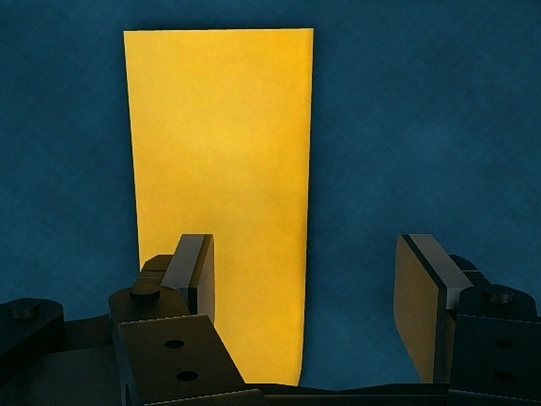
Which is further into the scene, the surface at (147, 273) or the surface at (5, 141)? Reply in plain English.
The farther one is the surface at (5, 141).
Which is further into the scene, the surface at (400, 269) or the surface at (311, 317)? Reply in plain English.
The farther one is the surface at (311, 317).
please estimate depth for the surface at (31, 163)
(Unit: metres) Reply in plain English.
Roughly 0.185 m from the viewpoint.
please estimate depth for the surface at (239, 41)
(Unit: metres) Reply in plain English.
0.174 m, roughly.
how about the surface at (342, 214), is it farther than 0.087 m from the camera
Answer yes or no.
Yes.
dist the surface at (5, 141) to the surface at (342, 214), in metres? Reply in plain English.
My estimate is 0.087 m.
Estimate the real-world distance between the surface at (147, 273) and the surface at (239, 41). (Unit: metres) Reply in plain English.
Around 0.059 m.
